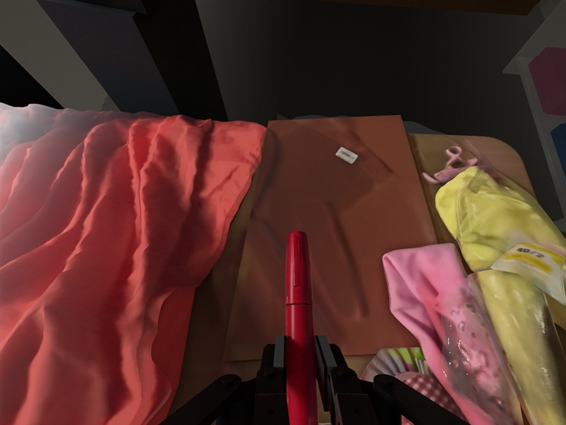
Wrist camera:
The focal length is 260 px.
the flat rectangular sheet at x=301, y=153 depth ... 345 mm
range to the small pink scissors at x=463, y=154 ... 340 mm
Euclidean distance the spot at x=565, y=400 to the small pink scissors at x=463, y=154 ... 260 mm
